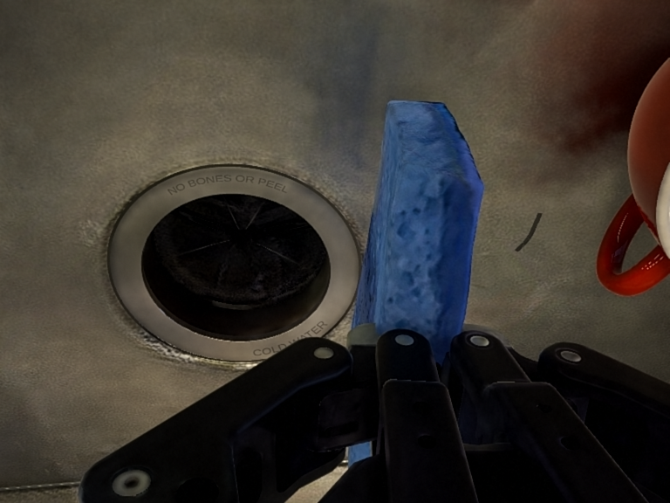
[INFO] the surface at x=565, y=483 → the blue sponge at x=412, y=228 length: 60 millimeters.
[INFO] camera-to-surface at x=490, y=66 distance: 217 millimeters.
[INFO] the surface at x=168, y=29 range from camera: 201 millimeters.
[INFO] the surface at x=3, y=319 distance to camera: 273 millimeters.
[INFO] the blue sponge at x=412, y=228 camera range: 126 millimeters.
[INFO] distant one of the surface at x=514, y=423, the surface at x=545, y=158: The surface at x=545, y=158.
